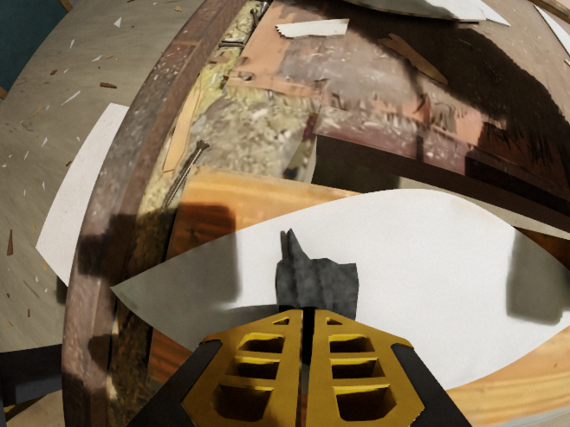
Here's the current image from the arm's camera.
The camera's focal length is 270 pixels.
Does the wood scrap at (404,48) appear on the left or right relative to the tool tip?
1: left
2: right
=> 2
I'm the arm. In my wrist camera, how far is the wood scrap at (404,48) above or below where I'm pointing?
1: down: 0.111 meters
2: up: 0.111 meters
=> 2
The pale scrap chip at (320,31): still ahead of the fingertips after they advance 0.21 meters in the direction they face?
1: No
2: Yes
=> 1
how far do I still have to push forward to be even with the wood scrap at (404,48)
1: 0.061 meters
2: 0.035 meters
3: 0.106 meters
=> 3
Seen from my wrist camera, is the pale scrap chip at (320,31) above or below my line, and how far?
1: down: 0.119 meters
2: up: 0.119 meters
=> 2
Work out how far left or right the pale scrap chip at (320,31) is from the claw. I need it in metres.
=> Right: 0.005 meters
